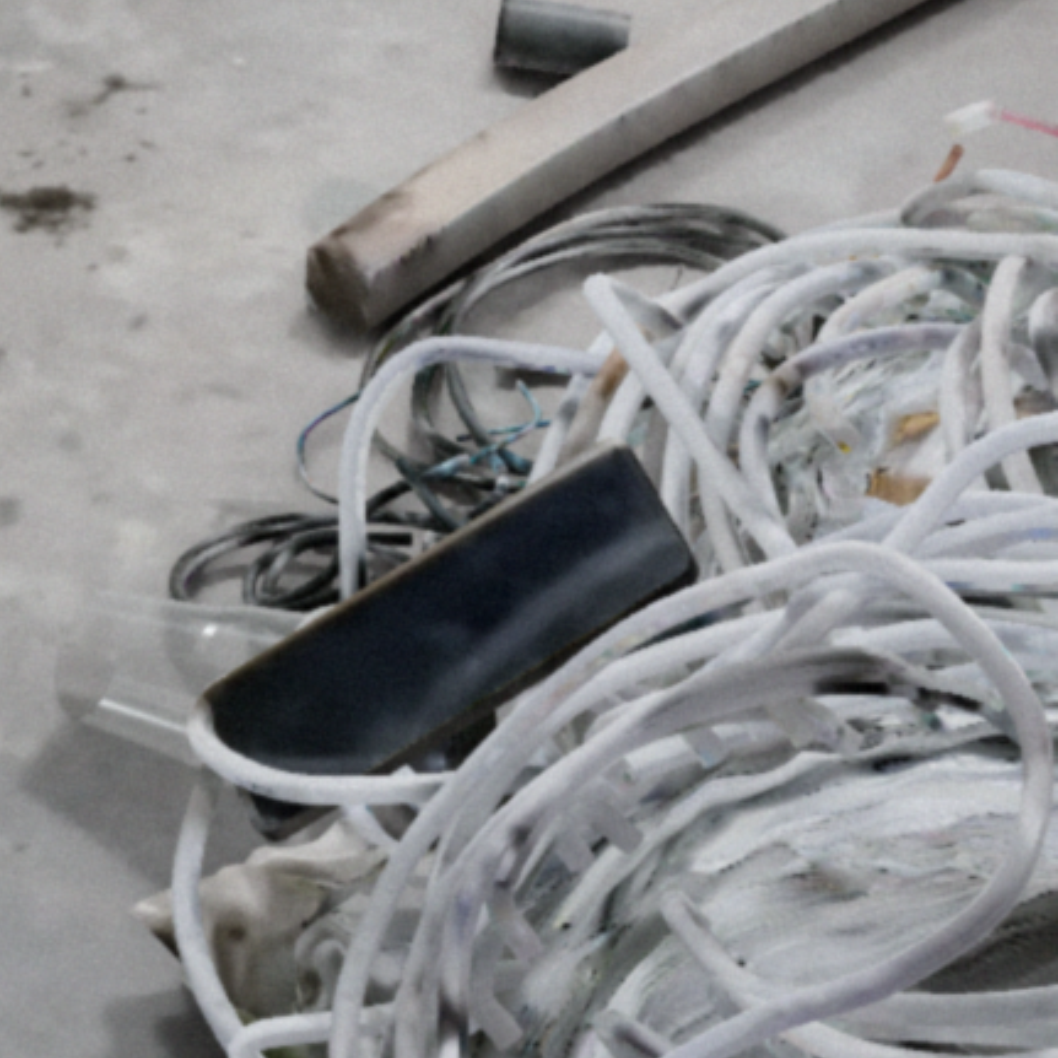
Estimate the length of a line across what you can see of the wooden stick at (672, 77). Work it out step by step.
Actual size ≈ 4.5 cm
Edges: (649, 36), (698, 122)
Size in pixels = √((698 − 649)² + (122 − 36)²) = 99 px
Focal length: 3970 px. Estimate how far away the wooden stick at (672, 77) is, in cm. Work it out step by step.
Depth = focal length × actual size / size in pixels = 3970 × 4.5 / 99 = 180.5 cm
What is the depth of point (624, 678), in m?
1.29
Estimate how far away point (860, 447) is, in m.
1.49
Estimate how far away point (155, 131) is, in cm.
178.5
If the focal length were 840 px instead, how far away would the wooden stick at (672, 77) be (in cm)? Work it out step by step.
Depth = focal length × actual size / size in pixels = 840 × 4.5 / 99 = 38.2 cm
